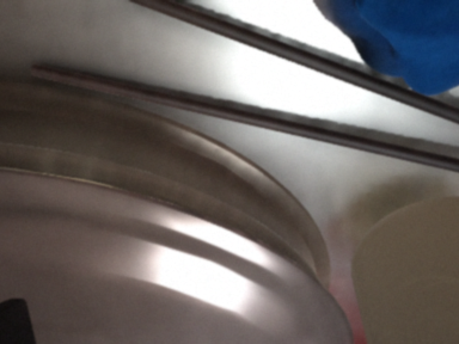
To bring the tool in line with the long dark chopsticks near (151,93), nudge it left.
Seen from the wrist camera, the long dark chopsticks near (151,93) sit off the gripper axis vertically, at three centimetres up.
Only counting the approach direction, the long dark chopsticks near (151,93) are forward of the fingertip plane by twelve centimetres.
Aligning the claw with the dark chopstick near (210,20) in the gripper's own frame takes one centimetre left and six centimetres up.
Measured left/right from the fingertips, the spot at (298,213) sits four centimetres right.
